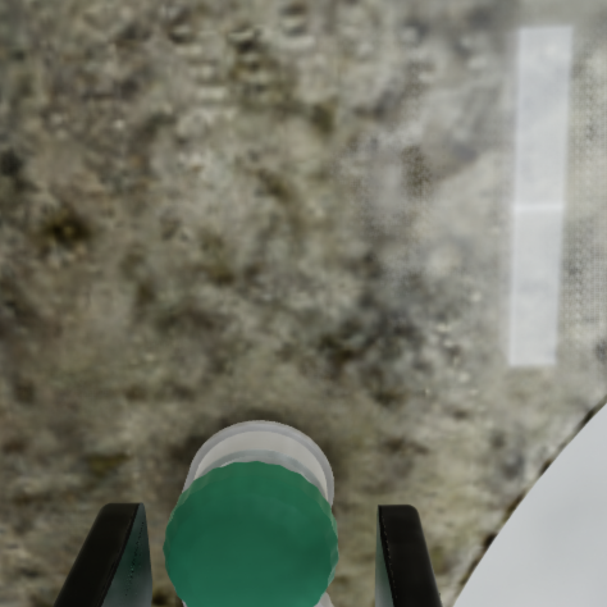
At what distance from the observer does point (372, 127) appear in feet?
0.423

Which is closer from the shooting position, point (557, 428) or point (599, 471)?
point (557, 428)

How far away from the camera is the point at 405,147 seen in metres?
0.130

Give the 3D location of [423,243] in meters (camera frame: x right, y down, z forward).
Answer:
(0.023, -0.011, 0.135)

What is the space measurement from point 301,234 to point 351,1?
0.042 m

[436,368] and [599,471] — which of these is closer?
[436,368]

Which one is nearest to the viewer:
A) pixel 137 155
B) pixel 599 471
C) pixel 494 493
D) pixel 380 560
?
pixel 380 560

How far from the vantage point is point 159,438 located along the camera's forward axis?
14.7 cm

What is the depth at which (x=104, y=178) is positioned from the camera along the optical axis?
0.433 ft

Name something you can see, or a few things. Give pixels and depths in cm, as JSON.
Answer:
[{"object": "small green cap", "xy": [286, 564], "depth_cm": 12.3}]

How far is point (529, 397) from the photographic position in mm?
144

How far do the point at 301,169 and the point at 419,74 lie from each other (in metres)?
0.027

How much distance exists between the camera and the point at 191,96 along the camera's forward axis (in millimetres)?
127

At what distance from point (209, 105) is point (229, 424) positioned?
0.064 m

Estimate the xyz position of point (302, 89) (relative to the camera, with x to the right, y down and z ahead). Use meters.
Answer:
(0.000, -0.039, 0.127)

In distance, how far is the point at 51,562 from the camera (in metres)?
0.156

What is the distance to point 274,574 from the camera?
123 mm

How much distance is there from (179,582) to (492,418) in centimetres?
6.9
